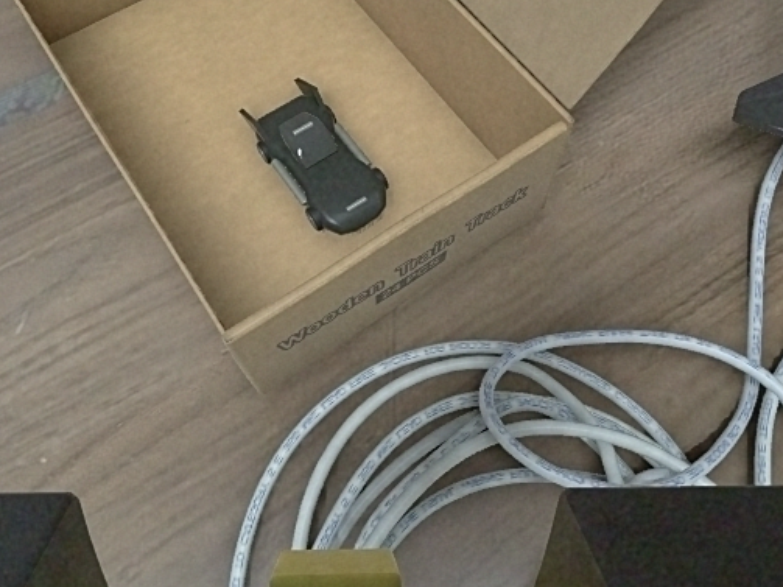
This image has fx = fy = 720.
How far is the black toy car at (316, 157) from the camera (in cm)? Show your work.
True size ≈ 3.5 cm
Opposite edges: (284, 182), (348, 134)
Size in pixels = √((348 − 284)² + (182 − 134)²) = 80 px
Depth = focal length × true size / size in pixels = 720 × 3.5 / 80 = 31.5 cm
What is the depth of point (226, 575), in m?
0.246
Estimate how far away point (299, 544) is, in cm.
24.0
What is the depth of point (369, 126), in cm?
32.2
